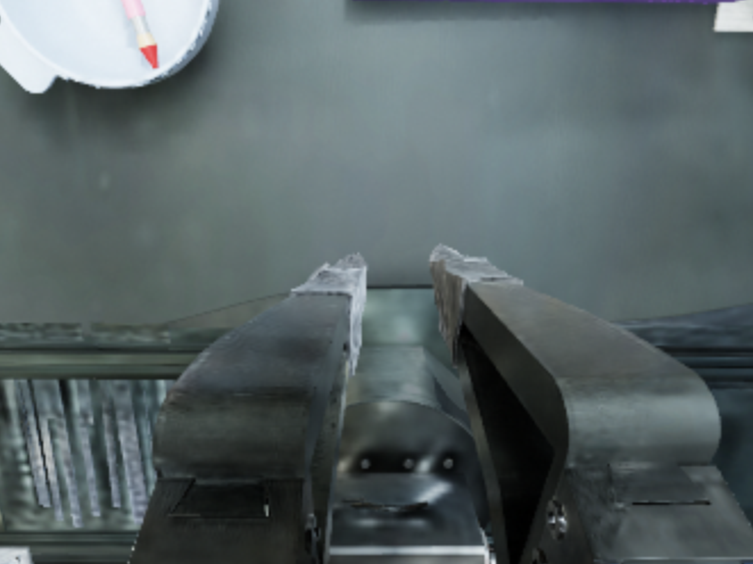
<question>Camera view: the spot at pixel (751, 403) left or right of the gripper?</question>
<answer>right</answer>
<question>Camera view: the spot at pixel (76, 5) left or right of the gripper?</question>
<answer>left</answer>
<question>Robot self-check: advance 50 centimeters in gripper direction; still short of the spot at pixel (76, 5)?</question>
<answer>No.</answer>
